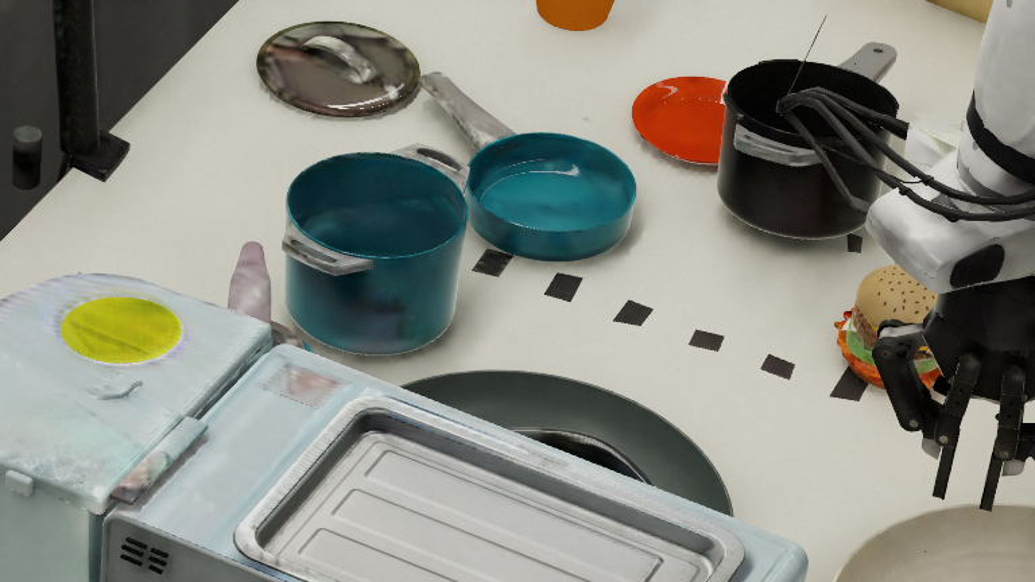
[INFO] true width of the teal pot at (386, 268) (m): 0.11
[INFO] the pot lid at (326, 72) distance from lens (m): 2.59
